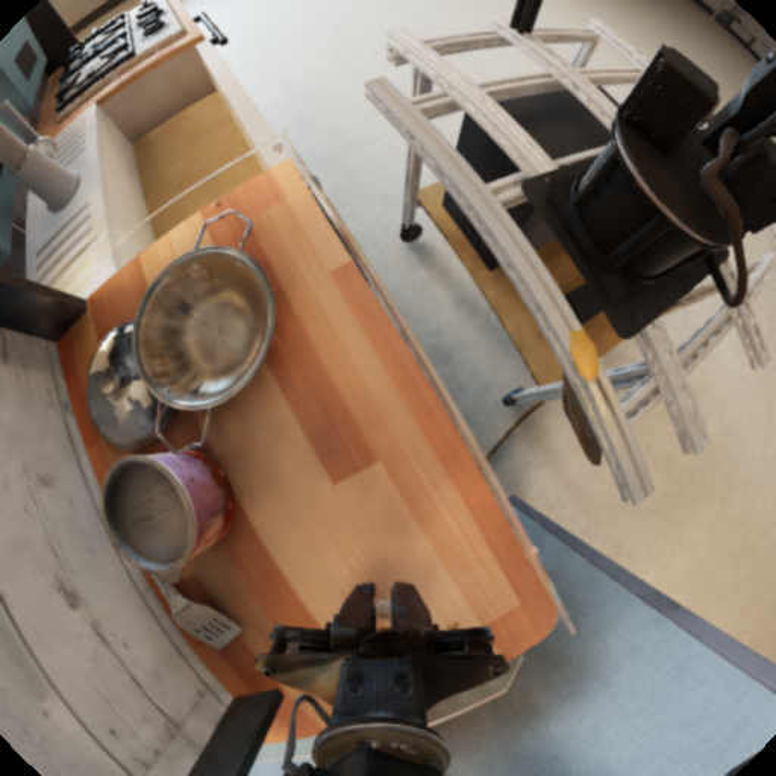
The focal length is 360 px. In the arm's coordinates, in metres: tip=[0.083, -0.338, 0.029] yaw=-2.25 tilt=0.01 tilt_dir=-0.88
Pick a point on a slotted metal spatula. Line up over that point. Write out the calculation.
Slotted metal spatula: at (181, 608)
Spot straight below the gripper: (384, 582)
Error right in the image ≈ -0.132 m
Error up in the image ≈ -0.027 m
Image right, in the arm's axes = (cos(yaw), sin(yaw)) = (cos(-2.25), sin(-2.25)) = (-0.628, -0.778)
Image up, in the arm's axes = (-sin(yaw), cos(yaw)) = (0.778, -0.628)
Move = error right × image right + error up × image up = -0.132 × (-0.628, -0.778) + (-0.027) × (0.778, -0.628) = (0.062, 0.120) m
Goal = tip + move = (0.083, -0.338) + (0.062, 0.120) = (0.145, -0.218) m
Distance to move = √(0.062² + 0.120²) = 0.135 m
Lined up already (within 0.02 m)? 0.135 ≥ 0.02, so no
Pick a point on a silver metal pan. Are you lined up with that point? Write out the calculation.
Silver metal pan: at (193, 323)
Spot straight below the gripper: (384, 582)
Error right in the image ≈ -0.124 m
Error up in the image ≈ 0.160 m
Image right, in the arm's axes = (cos(yaw), sin(yaw)) = (cos(-2.25), sin(-2.25)) = (-0.628, -0.778)
Image up, in the arm's axes = (-sin(yaw), cos(yaw)) = (0.778, -0.628)
Move = error right × image right + error up × image up = -0.124 × (-0.628, -0.778) + 0.160 × (0.778, -0.628) = (0.202, -0.004) m
Goal = tip + move = (0.083, -0.338) + (0.202, -0.004) = (0.285, -0.342) m
Distance to move = √(0.202² + (-0.004)²) = 0.202 m
Lined up (within 0.02 m)? 0.202 ≥ 0.02, so no
